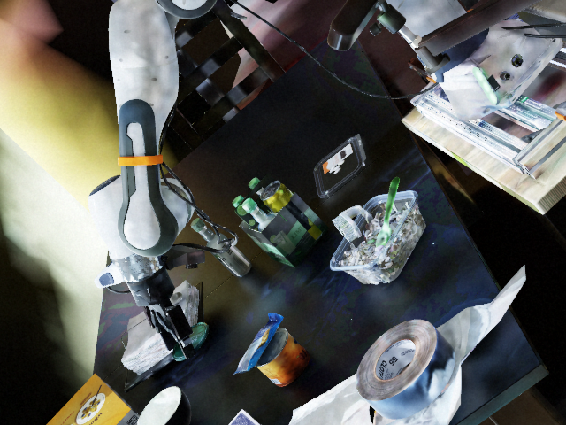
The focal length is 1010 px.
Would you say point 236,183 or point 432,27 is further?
point 236,183

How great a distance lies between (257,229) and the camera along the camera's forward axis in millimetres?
2104

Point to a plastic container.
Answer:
(332, 181)

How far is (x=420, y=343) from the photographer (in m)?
1.525

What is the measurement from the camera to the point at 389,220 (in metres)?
1.889

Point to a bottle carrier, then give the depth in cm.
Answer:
[272,241], 206.2 cm

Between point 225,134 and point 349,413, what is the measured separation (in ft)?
5.091

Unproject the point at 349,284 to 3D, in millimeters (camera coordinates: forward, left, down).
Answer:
(1895, -125, 135)

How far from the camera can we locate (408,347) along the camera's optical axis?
1573 mm

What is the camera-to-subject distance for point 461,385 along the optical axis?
4.830ft

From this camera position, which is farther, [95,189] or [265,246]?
[265,246]

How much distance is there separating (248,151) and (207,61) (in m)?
0.663

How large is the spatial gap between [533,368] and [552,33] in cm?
68.6

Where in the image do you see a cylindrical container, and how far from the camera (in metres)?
(292, 354), 1.779 metres

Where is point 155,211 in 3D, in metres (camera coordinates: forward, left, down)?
(1.656, 0.209, -0.002)

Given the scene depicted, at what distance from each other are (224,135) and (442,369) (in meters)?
1.651

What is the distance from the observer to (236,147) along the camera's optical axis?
2.867 meters

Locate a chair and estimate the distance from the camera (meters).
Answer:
[242, 33], 3.289 meters

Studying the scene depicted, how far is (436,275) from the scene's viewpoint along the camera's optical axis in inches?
67.59

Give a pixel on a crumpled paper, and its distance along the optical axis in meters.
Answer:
(439, 413), 1.454 meters

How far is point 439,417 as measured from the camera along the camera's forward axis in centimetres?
145.0

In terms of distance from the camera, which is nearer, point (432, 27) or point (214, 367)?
point (432, 27)
